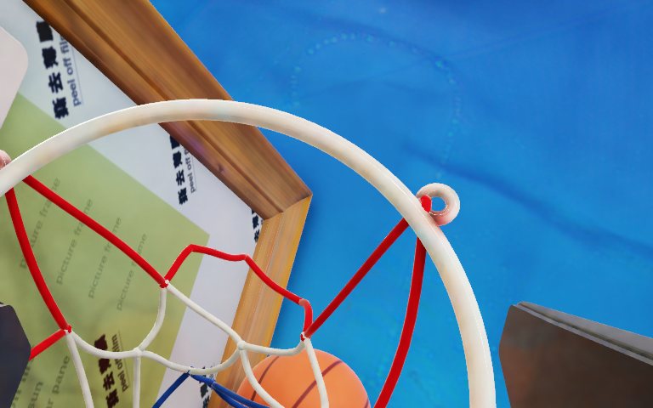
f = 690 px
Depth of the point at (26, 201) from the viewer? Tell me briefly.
From the lens, the point at (26, 201) is about 21.3 centimetres away.
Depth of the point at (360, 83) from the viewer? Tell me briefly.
From the lens, the point at (360, 83) is about 41.9 centimetres away.
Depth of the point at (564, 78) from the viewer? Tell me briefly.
From the lens, the point at (564, 78) is about 42.0 centimetres away.
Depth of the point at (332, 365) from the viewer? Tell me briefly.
From the lens, the point at (332, 365) is about 30.1 centimetres away.
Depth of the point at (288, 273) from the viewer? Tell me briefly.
From the lens, the point at (288, 273) is about 36.8 centimetres away.
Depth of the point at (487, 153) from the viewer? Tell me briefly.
From the lens, the point at (487, 153) is about 40.3 centimetres away.
